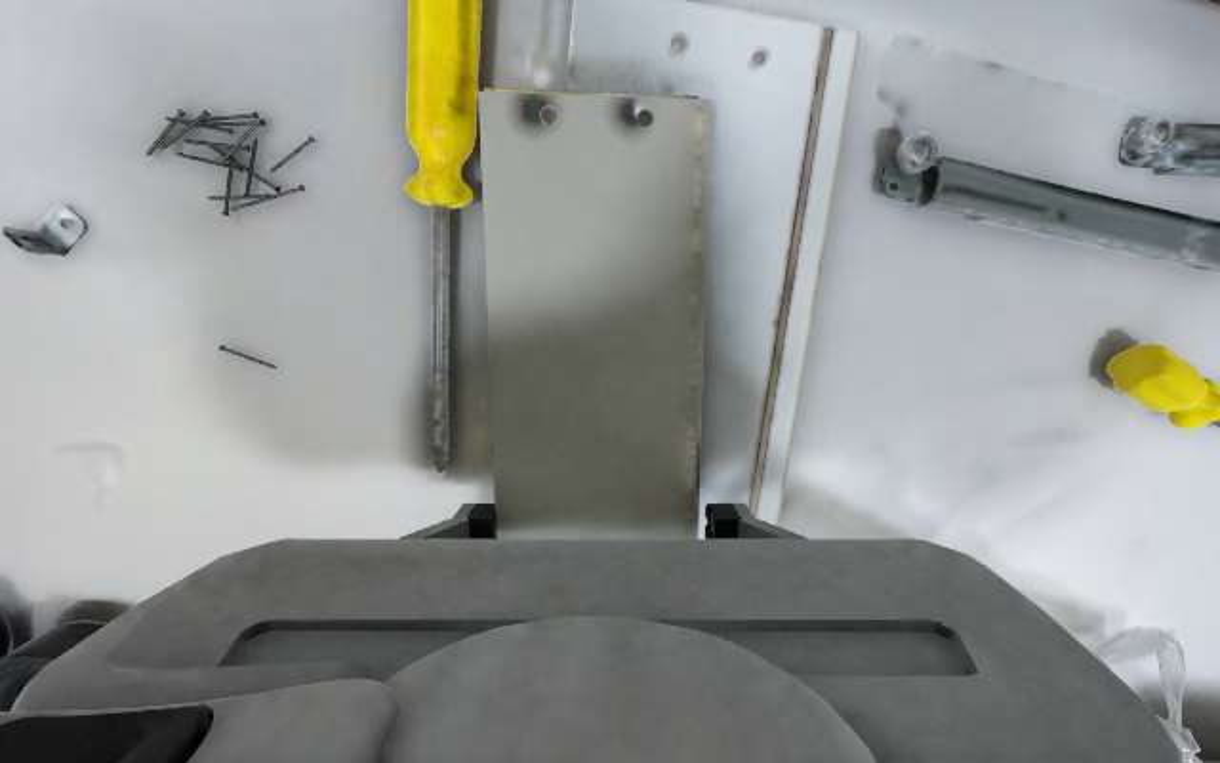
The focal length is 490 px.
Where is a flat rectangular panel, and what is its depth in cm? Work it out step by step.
Position in the image: (597, 279)
Endpoints: (488, 315), (704, 315)
Size in the image = 704 - 488 = 216 px
Physical size ≈ 7.7 cm
Distance = focal length × physical size / size in the image = 490 × 7.7 / 216 = 17.5 cm
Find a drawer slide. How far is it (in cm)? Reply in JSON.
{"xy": [1169, 243], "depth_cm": 21.8}
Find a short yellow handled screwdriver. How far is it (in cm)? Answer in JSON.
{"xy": [1154, 390], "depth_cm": 21.9}
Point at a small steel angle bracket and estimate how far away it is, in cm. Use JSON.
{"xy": [54, 229], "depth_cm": 18.4}
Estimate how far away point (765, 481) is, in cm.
21.4
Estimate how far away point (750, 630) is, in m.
0.102
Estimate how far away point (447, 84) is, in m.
0.171
